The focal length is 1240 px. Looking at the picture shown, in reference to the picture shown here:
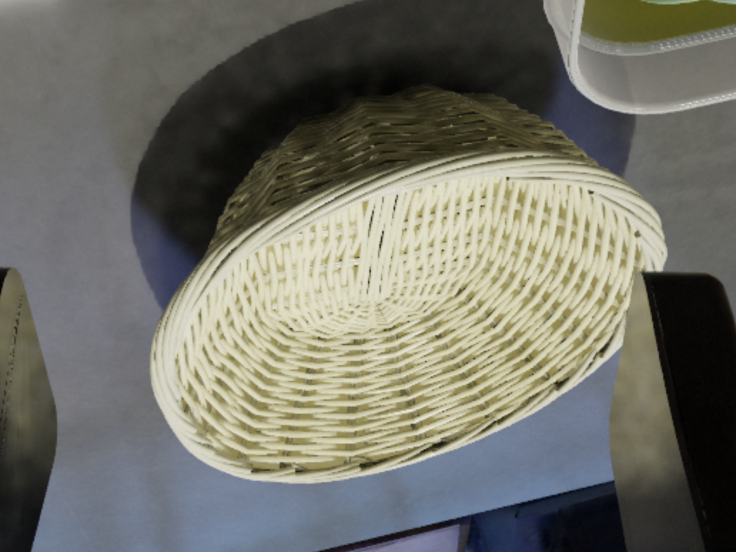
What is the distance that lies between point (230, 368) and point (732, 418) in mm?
368

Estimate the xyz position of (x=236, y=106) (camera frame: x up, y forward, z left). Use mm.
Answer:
(48, 348, 37)

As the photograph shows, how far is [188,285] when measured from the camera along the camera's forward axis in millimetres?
324

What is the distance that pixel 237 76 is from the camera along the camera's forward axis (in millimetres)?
337

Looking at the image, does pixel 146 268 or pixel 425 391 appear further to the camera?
pixel 425 391

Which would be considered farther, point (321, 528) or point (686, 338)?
point (321, 528)

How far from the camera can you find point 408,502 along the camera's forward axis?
2.428ft

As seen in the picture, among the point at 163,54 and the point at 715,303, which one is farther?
the point at 163,54

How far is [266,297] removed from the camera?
1.473ft

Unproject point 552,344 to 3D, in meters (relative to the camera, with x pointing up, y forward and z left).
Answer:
(-0.026, 0.472, -0.071)

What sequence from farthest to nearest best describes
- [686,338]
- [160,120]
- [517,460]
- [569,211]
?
[517,460] > [569,211] > [160,120] > [686,338]

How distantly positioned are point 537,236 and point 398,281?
56 millimetres

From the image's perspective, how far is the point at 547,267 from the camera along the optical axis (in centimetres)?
44.1

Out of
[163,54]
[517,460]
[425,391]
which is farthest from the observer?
[517,460]

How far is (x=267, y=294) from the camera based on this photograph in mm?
447

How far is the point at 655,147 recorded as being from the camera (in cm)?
43.1

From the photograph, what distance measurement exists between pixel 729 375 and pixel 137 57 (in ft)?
0.83

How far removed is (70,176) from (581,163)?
14.6cm

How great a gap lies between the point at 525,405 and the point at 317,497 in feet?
0.74

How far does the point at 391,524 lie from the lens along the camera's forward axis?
772 mm

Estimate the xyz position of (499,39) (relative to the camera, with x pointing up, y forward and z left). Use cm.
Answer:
(6.8, 35.2, -3.8)

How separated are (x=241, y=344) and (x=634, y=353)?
0.35 m

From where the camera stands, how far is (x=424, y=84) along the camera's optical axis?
0.36 m
